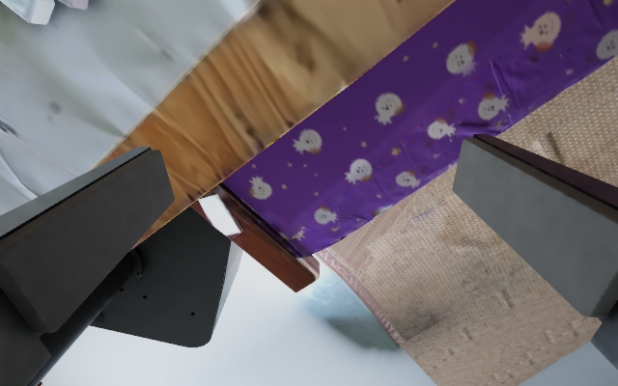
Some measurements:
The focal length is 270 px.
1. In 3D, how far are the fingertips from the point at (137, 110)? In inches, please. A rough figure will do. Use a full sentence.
Measured from the fingertips, the point at (137, 110) is 4 inches away.
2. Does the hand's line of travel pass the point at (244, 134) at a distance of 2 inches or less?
yes
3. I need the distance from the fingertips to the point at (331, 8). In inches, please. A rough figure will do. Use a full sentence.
The point at (331, 8) sits 3 inches from the gripper's fingertips.
